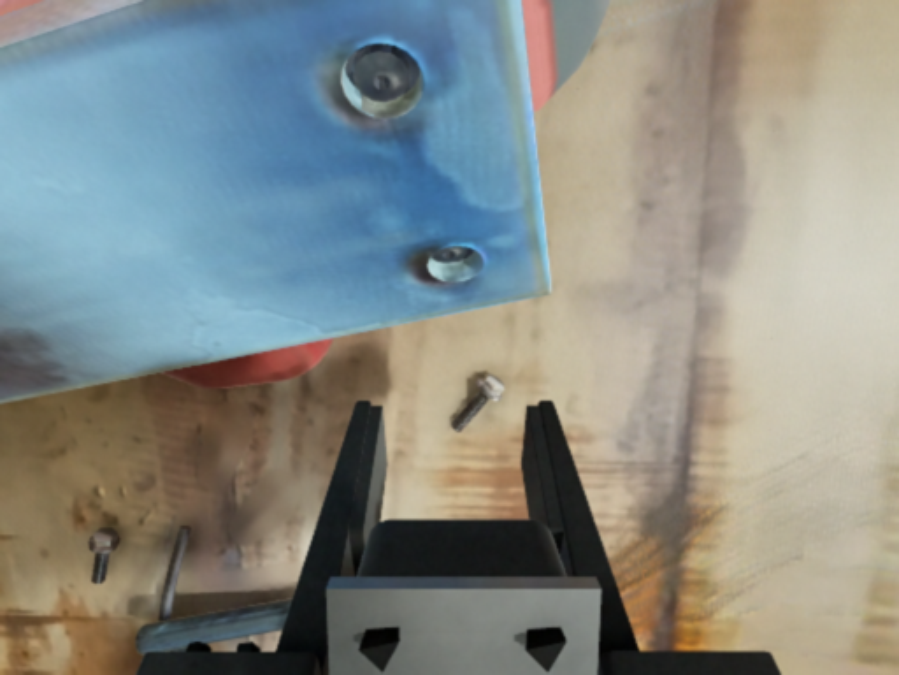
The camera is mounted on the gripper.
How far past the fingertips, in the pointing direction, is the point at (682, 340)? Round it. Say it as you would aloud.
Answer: eight centimetres
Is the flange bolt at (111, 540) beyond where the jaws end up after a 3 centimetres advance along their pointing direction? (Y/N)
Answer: Y
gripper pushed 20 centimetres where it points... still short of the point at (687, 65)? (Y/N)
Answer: N
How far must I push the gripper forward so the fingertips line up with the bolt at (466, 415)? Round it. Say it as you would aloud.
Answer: six centimetres
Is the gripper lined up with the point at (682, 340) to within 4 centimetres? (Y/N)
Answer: N
